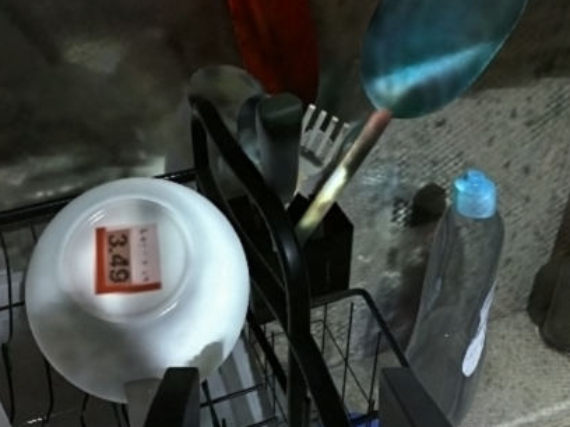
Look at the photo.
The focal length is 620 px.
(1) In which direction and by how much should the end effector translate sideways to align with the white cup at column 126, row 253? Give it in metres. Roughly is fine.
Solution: About 0.07 metres left.
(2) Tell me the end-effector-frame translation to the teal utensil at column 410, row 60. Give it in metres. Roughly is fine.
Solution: It's 0.07 metres right, 0.10 metres up and 0.19 metres forward.
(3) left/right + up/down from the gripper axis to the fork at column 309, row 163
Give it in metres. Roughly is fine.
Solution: Go 0.02 metres right and 0.05 metres up.
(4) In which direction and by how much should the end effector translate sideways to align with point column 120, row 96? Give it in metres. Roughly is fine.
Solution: About 0.11 metres left.
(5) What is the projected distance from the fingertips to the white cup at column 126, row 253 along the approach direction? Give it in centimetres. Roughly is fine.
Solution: Looks like 13 centimetres.
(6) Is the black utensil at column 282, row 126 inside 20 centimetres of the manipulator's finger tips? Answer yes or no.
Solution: yes
